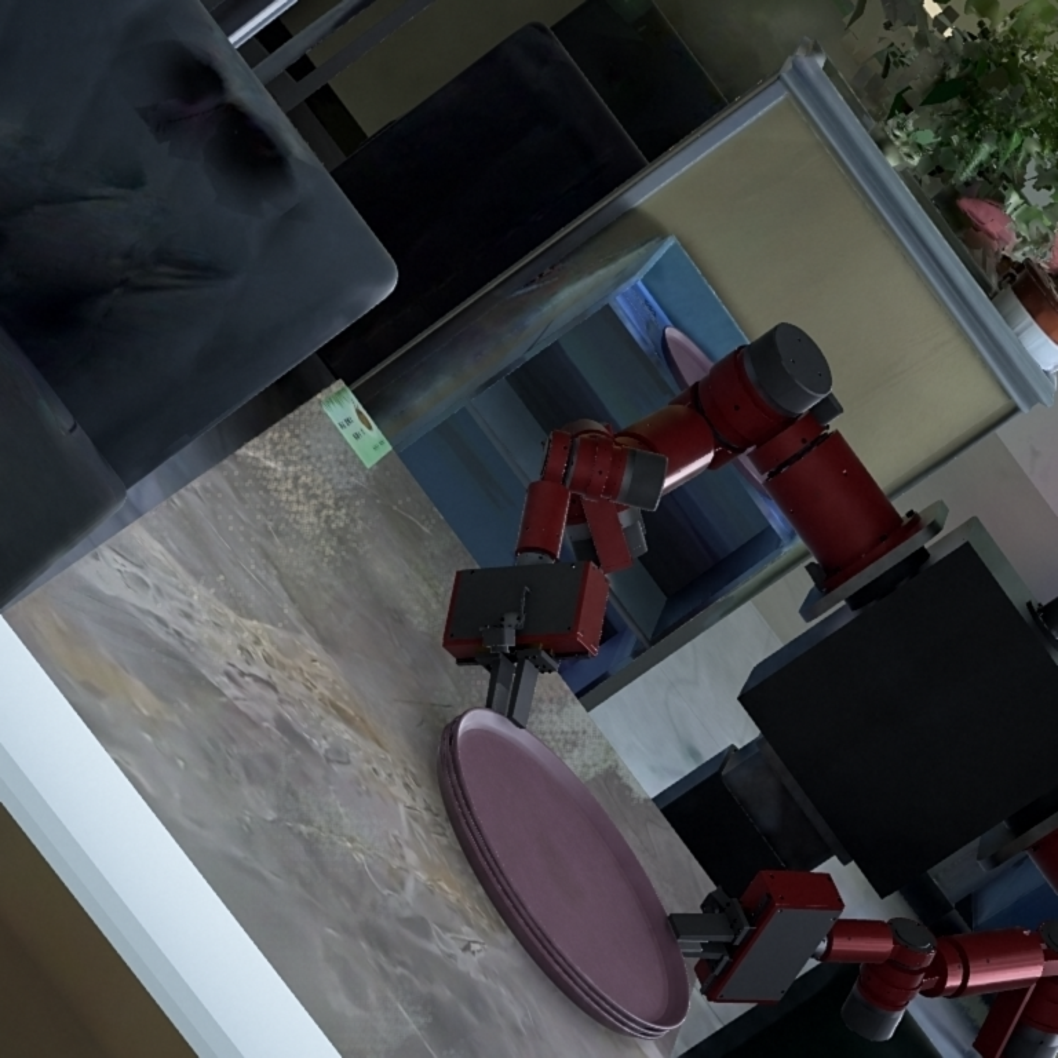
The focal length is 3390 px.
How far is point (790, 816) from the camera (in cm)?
383.7
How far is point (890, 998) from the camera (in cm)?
340.0
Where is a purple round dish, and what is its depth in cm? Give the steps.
Position in the image: (496, 772)
Opposite edges: (465, 711), (676, 1027)
Span in pixels = √((676 - 465)² + (1027 - 711)²) = 380 px
True span ≈ 35.4 cm
Distance = focal length · true span / span in pixels = 3390 · 35.4 / 380 = 315.8 cm
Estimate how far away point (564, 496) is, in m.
3.321
